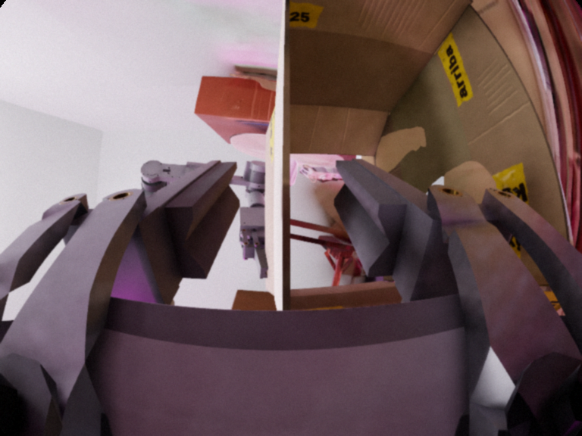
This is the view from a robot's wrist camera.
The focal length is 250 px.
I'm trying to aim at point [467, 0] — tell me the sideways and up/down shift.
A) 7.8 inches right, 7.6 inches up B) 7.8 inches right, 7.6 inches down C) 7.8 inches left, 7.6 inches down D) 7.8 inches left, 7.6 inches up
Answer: A
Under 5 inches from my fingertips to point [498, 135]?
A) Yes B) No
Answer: B
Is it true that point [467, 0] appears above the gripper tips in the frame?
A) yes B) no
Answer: A
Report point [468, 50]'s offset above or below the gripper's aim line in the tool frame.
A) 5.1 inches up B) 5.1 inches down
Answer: A
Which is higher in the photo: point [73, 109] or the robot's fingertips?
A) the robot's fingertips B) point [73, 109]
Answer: B
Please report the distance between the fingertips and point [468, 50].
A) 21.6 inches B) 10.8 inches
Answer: B
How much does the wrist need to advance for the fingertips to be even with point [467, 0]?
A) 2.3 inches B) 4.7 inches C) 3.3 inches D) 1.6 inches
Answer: B
